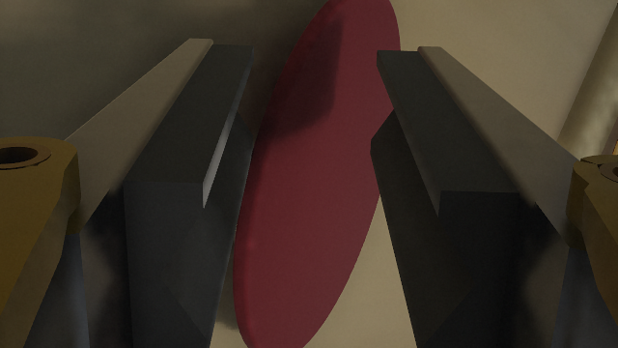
Distance of the spot at pixel (87, 14) from camera < 6 centimeters?
Nope.
For this photo, is the spot at pixel (89, 117) or the spot at pixel (180, 323) closer to the camera? Reply in plain English.
Between the spot at pixel (180, 323) and the spot at pixel (89, 117), the nearer to the camera turns out to be the spot at pixel (180, 323).
Give the depth of the spot at pixel (71, 105) relative to the camera. Reply in plain English.
Looking through the camera, the spot at pixel (71, 105) is about 12.5 centimeters away.
